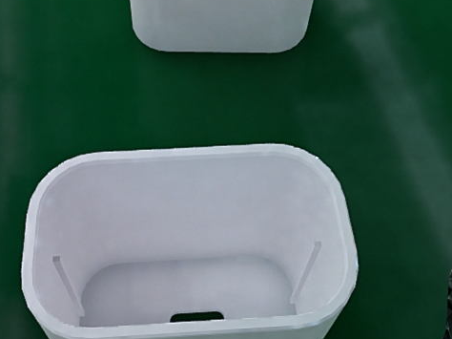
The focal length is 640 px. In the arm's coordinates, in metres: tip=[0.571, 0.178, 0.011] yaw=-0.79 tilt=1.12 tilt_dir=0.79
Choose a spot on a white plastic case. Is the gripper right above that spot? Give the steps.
White plastic case: at (259, 229)
Where the gripper would land: (178, 320)
Gap right in the picture ≈ 0.015 m
Gap up in the picture ≈ 0.012 m
Picture right, in the arm's axes = (cos(yaw), sin(yaw)) = (cos(-0.79), sin(-0.79)) = (0.704, -0.710)
Picture up, in the arm's axes = (-sin(yaw), cos(yaw)) = (0.710, 0.704)
Move = gap right · picture right + gap up · picture up = 0.015 · (0.704, -0.710) + 0.012 · (0.710, 0.704) = (0.019, -0.002) m
New position = tip + move = (0.571, 0.178) + (0.019, -0.002) = (0.590, 0.176) m
Distance to move = √(0.019² + (-0.002)²) = 0.019 m
Lined up (within 0.02 m)? 0.019 < 0.02, so yes
